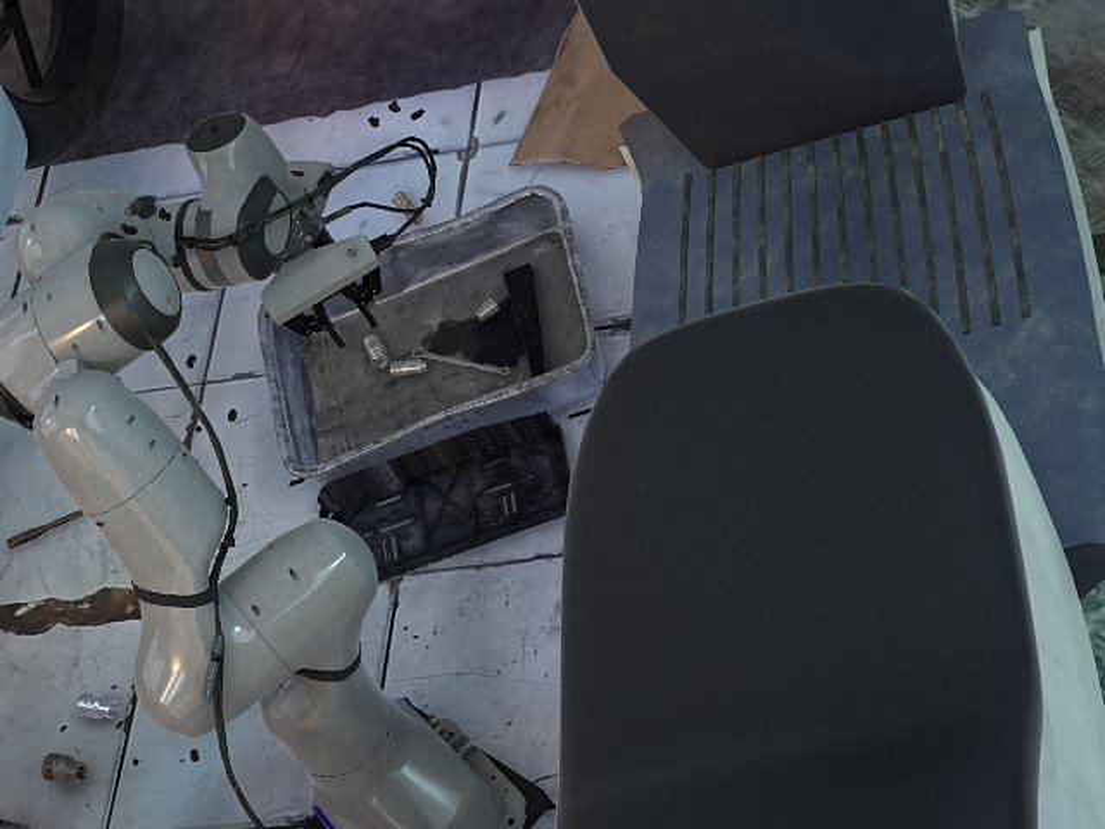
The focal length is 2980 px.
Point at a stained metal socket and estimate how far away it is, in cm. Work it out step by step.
Pixel: (66, 767)
Opposite edges: (41, 764), (86, 773)
Span in pixels = √((86 - 41)² + (773 - 764)²) = 46 px
Physical span ≈ 4.9 cm
Distance = focal length · physical span / span in pixels = 2980 · 4.9 / 46 = 317.4 cm
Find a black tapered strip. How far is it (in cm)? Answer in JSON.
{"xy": [524, 297], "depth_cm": 338.4}
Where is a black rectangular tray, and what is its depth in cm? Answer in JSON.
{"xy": [458, 467], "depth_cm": 329.2}
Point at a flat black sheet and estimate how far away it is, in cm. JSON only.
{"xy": [496, 342], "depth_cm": 337.7}
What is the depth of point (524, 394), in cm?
326.2
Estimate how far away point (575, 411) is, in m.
3.28
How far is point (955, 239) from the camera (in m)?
2.69
